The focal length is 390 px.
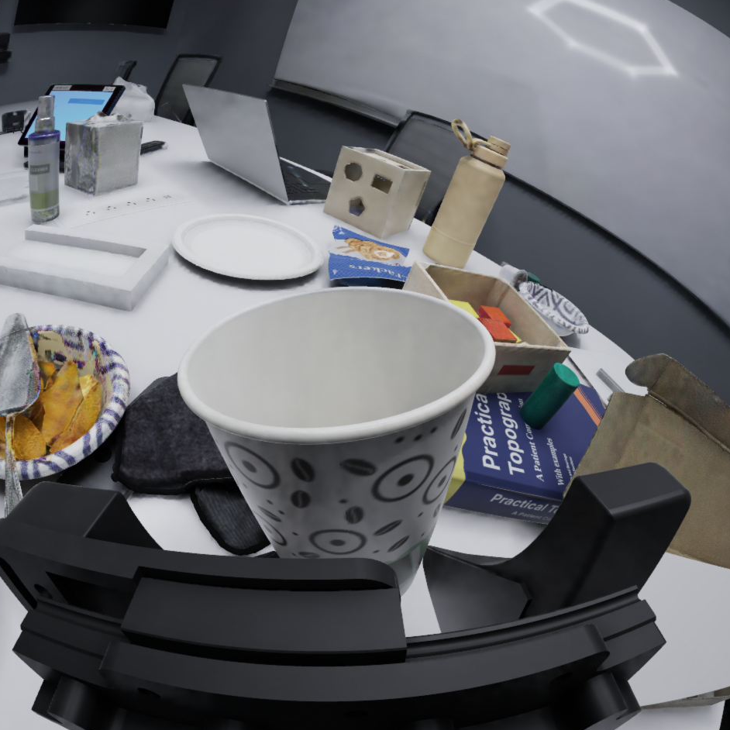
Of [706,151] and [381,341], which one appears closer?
[381,341]

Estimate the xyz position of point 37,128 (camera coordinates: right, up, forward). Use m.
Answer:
(-0.455, 0.332, 0.326)

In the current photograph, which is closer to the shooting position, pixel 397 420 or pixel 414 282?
pixel 397 420

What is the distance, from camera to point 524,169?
150.1 centimetres

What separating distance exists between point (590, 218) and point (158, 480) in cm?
181.7

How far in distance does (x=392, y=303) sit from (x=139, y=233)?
0.49 m

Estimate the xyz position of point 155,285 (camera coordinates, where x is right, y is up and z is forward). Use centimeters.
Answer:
(-23.8, 9.0, 38.8)

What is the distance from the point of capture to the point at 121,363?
0.24 meters

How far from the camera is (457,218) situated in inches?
25.17

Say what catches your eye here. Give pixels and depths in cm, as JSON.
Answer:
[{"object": "white rectangular tray", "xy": [70, 270], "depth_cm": 32.1}, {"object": "patterned paper cup", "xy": [384, 404], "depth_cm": 15.9}, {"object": "tissue box", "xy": [113, 162], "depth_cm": 51.8}, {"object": "white plate", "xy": [245, 235], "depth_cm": 54.0}, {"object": "wooden shape sorter cube", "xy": [393, 195], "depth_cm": 64.9}, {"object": "laptop", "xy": [228, 132], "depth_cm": 65.6}]

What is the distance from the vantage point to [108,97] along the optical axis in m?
0.56

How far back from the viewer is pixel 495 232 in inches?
68.52

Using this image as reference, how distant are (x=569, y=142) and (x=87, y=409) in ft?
6.10

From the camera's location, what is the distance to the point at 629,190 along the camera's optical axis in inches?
50.35

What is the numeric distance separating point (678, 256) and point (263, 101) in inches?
67.74

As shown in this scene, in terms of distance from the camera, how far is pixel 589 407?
39.5 centimetres

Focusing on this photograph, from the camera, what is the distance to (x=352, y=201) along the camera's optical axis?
793 mm

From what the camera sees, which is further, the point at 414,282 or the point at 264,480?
the point at 414,282
